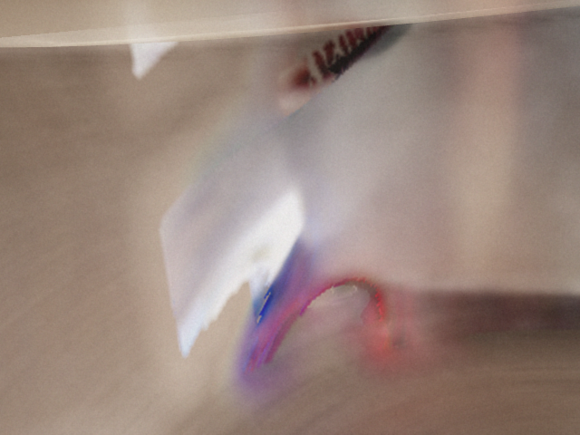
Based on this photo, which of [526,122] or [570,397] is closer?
[570,397]

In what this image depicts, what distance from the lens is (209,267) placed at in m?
0.258

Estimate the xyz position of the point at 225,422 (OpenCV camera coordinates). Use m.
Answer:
(-0.027, 0.086, 0.257)

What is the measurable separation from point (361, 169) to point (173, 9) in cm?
20.5

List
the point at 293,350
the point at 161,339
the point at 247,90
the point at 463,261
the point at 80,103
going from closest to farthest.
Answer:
the point at 80,103 → the point at 161,339 → the point at 247,90 → the point at 293,350 → the point at 463,261

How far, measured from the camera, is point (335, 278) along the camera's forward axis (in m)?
0.306

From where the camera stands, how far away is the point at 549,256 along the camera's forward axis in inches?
12.50

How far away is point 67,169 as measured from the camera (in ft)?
0.627

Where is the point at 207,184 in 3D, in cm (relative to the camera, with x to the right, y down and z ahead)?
(-3.4, -1.4, 25.4)

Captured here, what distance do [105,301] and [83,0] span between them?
0.145 meters

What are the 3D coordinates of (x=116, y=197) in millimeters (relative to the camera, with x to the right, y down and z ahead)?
(-60, -7, 213)

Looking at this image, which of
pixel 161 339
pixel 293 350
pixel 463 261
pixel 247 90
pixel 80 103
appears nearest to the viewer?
pixel 80 103

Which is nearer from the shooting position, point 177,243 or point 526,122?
point 177,243

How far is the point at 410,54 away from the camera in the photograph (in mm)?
294

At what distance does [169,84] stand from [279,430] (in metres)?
0.152

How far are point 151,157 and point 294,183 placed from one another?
7.8 cm

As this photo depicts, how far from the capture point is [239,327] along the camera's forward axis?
0.274m

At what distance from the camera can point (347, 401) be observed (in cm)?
28.6

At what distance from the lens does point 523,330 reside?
0.317m

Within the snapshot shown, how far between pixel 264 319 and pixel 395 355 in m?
0.074

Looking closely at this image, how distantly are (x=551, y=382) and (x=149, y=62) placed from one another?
0.762 ft

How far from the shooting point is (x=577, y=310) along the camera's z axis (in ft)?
1.030

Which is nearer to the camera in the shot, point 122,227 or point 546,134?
point 122,227
